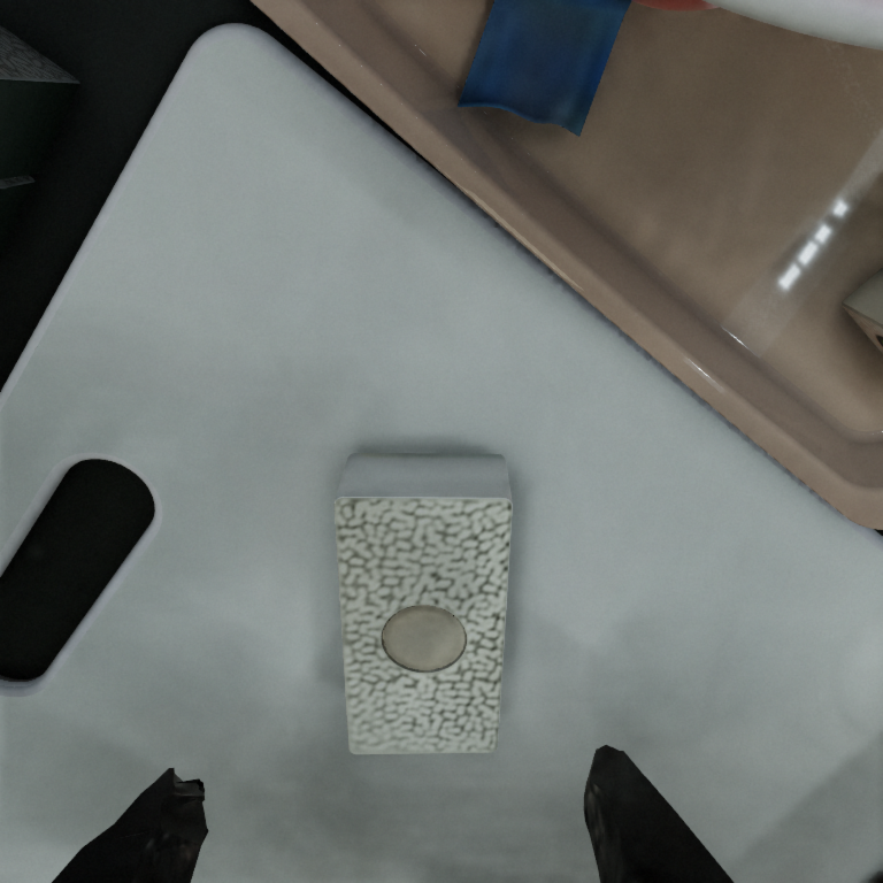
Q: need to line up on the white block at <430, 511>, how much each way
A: 0.5 cm to the right; 2.8 cm up.
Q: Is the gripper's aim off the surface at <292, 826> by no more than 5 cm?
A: No.
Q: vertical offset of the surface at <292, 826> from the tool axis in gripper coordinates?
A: 9.5 cm down.
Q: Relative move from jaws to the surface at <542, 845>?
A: 3.8 cm to the right; 10.2 cm down; 6.0 cm forward.
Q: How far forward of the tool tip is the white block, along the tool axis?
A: 4.0 cm.
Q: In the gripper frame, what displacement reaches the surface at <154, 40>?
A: 4.7 cm to the left; 11.4 cm up; 7.0 cm forward.
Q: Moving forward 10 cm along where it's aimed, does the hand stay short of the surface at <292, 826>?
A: No.
